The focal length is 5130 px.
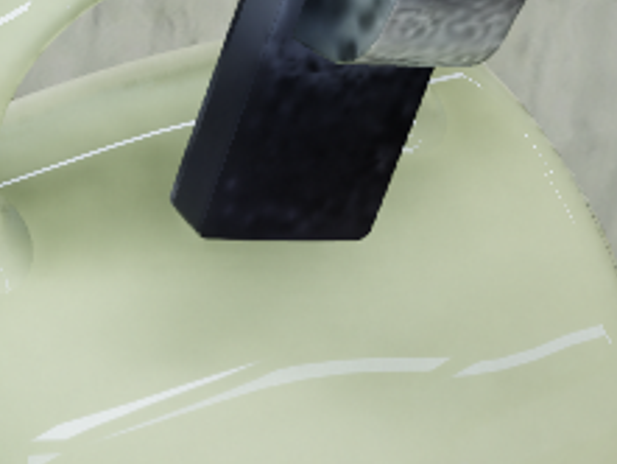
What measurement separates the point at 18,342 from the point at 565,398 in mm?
61

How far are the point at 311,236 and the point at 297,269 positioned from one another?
0.073 feet

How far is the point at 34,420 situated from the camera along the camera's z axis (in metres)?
0.525

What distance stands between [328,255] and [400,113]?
3.2 cm

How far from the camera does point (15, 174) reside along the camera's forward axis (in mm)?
545

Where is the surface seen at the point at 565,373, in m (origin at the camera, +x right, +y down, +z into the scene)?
(0.027, 0.015, 0.548)

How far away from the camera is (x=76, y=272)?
1.754ft

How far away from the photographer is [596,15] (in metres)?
0.712

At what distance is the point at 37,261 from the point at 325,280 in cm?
3.0

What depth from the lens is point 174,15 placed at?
71.3 cm

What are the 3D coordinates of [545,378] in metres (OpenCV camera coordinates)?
(0.025, 0.016, 0.547)

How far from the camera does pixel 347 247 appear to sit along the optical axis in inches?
21.35

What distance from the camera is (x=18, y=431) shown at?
524mm

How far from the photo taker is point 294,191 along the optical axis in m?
0.513

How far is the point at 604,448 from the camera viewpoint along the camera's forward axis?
0.551 metres

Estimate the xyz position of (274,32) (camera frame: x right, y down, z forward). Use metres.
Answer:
(-0.003, -0.019, 0.499)

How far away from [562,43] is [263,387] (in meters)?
0.183

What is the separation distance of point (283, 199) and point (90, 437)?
1.34 inches
